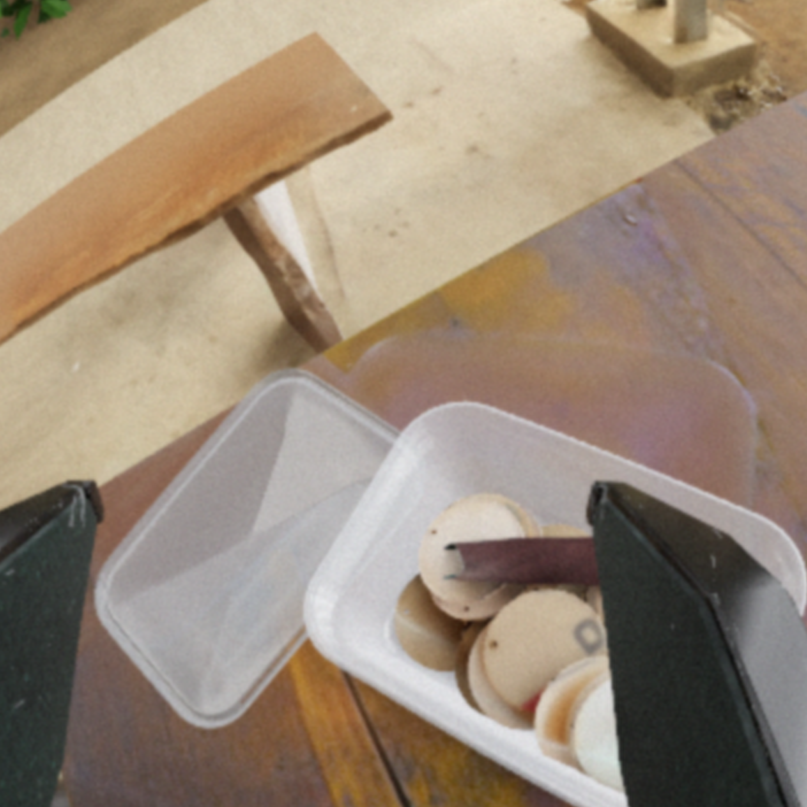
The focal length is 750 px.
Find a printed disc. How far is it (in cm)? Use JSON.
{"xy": [523, 642], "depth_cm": 27.8}
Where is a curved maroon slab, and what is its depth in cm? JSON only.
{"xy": [527, 564], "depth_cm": 28.9}
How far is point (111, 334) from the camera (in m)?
1.610
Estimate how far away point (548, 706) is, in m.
0.258
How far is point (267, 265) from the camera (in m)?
1.122
